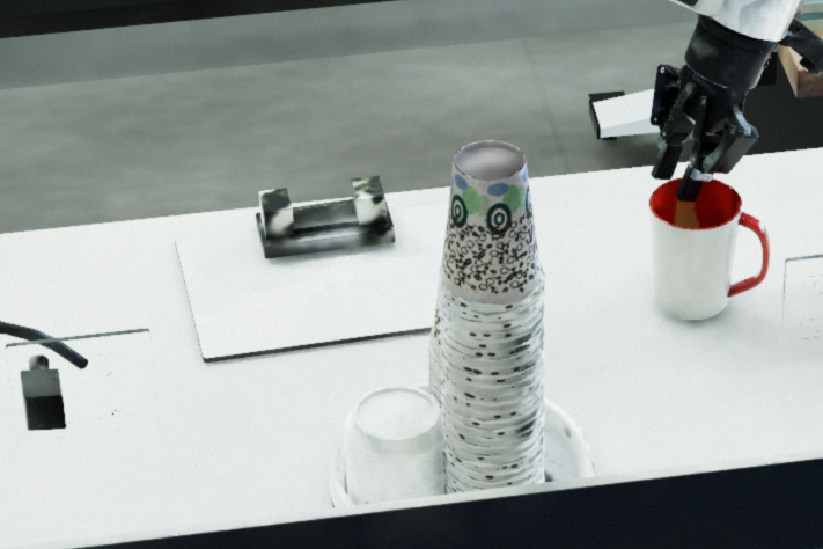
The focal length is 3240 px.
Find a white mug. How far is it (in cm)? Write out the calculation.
Location: (699, 244)
Edge pixels: (650, 248), (770, 248)
Apparent span = 770 - 650 = 120 px
Physical span ≈ 11.4 cm
Distance from the camera = focal length × physical span / apparent span = 3240 × 11.4 / 120 = 307.8 cm
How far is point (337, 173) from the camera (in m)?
4.816
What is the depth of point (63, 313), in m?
3.119
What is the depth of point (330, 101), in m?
4.968
